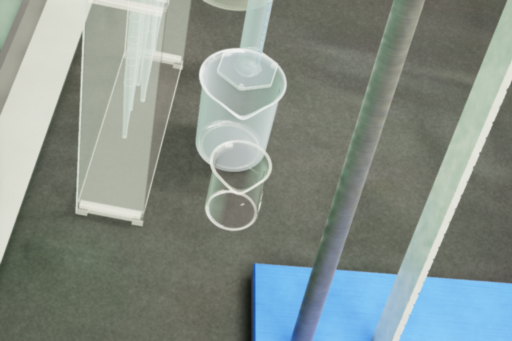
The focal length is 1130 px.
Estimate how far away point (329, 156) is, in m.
0.780
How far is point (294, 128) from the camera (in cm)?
79.2
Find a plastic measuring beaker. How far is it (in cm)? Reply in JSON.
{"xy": [249, 75], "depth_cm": 75.1}
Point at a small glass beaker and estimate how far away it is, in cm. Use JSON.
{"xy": [234, 167], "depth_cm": 72.5}
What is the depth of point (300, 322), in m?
0.622
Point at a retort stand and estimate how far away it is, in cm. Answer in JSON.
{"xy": [382, 305], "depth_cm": 68.8}
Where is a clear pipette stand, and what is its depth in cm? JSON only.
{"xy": [140, 44], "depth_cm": 59.8}
